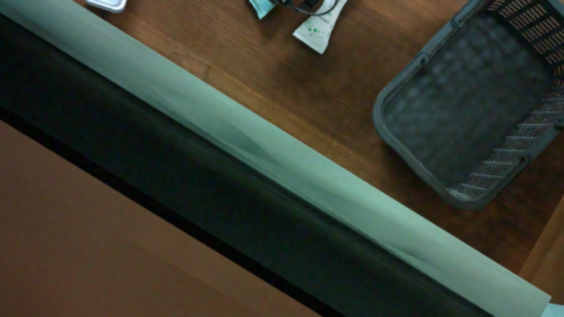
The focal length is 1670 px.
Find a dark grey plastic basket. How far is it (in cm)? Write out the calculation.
Pixel: (465, 70)
Edge pixels: (434, 34), (547, 145)
Size in pixels = sqrt((547 - 434)^2 + (145 - 34)^2) = 158 px
Real size: about 30.5 cm
Distance = focal length * real size / size in pixels = 1670 * 30.5 / 158 = 322.4 cm
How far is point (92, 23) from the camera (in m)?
2.085
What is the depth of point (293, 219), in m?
3.070
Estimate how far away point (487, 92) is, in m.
3.456
